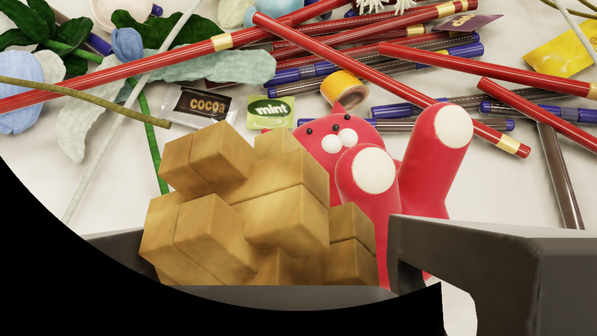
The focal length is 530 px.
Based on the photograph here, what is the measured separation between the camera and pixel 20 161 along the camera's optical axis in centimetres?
31.2

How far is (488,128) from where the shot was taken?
0.299 meters

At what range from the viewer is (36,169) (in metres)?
0.309

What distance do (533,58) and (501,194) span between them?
10.2 cm

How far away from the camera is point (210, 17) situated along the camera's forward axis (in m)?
0.370

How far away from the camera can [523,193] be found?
0.292 m

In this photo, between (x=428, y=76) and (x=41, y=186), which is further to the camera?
(x=428, y=76)

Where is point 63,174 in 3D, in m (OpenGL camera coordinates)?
(-0.135, -0.004, -0.307)

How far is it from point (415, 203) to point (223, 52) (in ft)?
0.514

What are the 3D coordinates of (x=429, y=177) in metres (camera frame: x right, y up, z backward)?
(0.053, -0.004, -0.217)

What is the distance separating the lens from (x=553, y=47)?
1.110 feet

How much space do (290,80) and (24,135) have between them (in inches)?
6.47

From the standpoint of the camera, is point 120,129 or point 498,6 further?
point 498,6

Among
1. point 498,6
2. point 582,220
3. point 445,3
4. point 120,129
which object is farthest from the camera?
point 498,6

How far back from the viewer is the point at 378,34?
34.3 cm

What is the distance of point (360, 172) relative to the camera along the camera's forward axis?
19.0 centimetres

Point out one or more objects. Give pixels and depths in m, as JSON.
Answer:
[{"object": "red chopstick", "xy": [484, 70], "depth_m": 0.312}, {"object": "thin rod", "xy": [95, 163], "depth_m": 0.287}]

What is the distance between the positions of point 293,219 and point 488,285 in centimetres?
4.6
